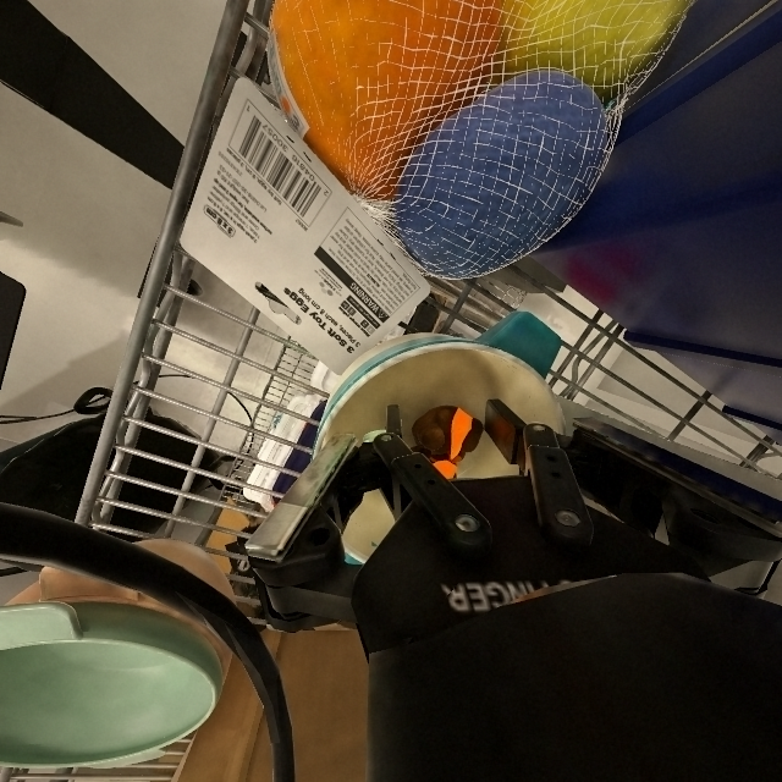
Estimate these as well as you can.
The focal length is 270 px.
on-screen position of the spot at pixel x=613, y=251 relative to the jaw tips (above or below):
Above
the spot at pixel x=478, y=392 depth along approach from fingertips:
1.6 cm
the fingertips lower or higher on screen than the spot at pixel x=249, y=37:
Lower
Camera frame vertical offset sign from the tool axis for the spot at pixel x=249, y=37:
Up
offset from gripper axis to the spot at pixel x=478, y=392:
Right: 2.7 cm and up: 0.9 cm
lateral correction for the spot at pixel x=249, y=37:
Left
